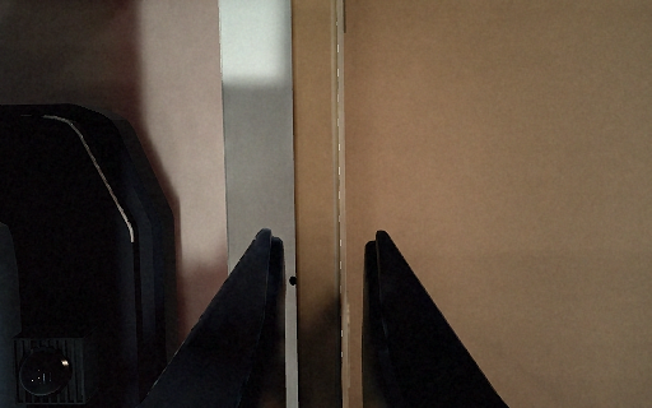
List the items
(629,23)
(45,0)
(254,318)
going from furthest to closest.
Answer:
(45,0)
(629,23)
(254,318)

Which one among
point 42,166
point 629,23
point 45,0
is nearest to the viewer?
point 629,23

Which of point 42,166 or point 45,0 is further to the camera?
point 45,0

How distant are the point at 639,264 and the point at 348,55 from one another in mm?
72

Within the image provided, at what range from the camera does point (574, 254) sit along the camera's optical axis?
0.511 ft

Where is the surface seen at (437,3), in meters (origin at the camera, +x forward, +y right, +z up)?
(0.151, 0.022, 0.039)

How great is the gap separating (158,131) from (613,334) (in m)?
0.818

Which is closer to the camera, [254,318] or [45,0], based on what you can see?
[254,318]

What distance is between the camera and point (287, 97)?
171 mm

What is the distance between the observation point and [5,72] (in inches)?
36.36

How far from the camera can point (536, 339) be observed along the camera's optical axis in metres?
0.157

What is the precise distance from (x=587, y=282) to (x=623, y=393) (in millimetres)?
24

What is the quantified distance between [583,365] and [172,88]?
0.815m

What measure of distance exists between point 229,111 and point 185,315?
80.5cm

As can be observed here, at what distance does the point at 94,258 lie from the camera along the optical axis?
0.805m

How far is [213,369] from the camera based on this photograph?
0.253ft

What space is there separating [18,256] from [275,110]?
712 mm

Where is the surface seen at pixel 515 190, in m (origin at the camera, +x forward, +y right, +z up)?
(0.155, 0.038, 0.003)

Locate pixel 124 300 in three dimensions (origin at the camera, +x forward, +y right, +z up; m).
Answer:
(0.809, -0.211, -0.101)

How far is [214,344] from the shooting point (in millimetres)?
80

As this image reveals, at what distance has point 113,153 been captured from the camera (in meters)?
0.817

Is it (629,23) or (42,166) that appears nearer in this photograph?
(629,23)

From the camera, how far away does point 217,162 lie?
0.926 metres
